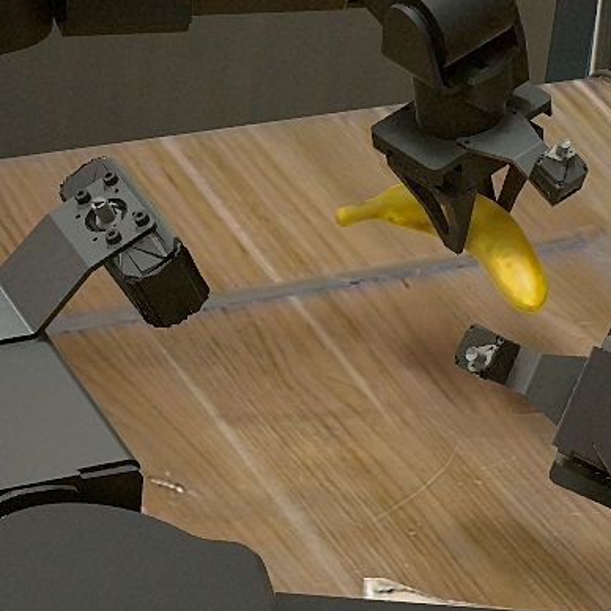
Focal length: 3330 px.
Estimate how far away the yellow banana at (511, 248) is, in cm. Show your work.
Physical size ≈ 3.5 cm
Edges: (485, 270), (527, 236)
Size in pixels = √((527 − 485)² + (270 − 236)²) = 54 px
Depth = focal length × physical size / size in pixels = 3330 × 3.5 / 54 = 215.8 cm
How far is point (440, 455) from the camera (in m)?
2.12
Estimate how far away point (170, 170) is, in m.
2.38
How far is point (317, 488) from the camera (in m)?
2.07
